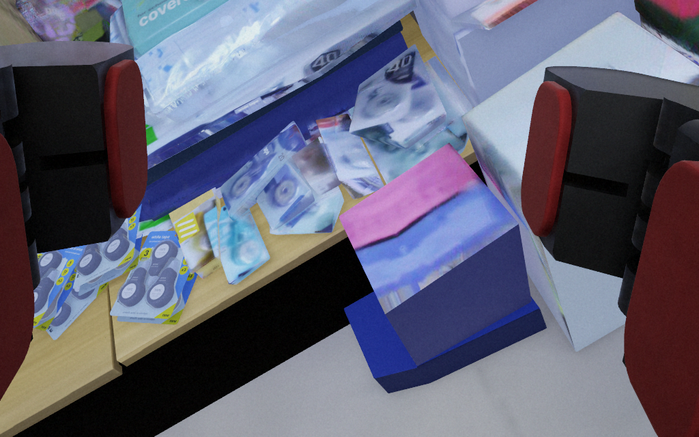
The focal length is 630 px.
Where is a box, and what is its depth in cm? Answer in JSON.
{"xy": [406, 243], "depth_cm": 81.5}
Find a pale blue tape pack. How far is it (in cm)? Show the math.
Position in the image: (392, 119)
Edges: (357, 136), (432, 80)
Size in the image = √((432 − 357)² + (136 − 80)²) = 94 px
Real size ≈ 14.5 cm
Depth = focal length × real size / size in the image = 630 × 14.5 / 94 = 97.2 cm
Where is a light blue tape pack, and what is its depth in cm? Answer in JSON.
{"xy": [280, 208], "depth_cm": 96.5}
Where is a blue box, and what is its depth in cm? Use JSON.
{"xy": [392, 363], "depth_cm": 97.1}
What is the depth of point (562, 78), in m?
0.142
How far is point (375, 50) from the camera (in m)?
1.078
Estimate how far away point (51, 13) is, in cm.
109.6
